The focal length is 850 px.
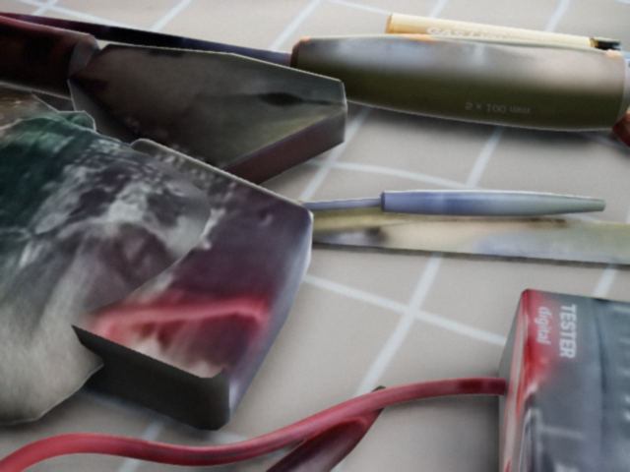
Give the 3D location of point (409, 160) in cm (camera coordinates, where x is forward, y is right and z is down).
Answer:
(25.5, 2.8, -2.3)

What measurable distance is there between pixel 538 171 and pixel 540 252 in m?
0.038

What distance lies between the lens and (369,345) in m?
0.202

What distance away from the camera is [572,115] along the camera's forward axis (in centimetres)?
25.3

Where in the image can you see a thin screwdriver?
(511, 202)

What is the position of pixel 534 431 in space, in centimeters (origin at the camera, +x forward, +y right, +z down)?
(15.3, 4.0, 3.5)

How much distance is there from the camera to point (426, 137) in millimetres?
264

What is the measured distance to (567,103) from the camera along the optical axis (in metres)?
0.251

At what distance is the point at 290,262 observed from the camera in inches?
7.68

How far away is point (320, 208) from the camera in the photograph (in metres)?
0.227

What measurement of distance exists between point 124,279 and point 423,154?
11.0 centimetres

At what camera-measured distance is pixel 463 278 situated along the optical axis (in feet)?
0.723

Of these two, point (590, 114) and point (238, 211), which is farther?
point (590, 114)

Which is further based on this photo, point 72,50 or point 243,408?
point 72,50

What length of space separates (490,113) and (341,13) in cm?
8.8

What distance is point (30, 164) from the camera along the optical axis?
205 millimetres

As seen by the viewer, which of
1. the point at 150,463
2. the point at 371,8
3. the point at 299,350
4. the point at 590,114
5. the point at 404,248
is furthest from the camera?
the point at 371,8

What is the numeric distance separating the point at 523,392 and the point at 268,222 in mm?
72
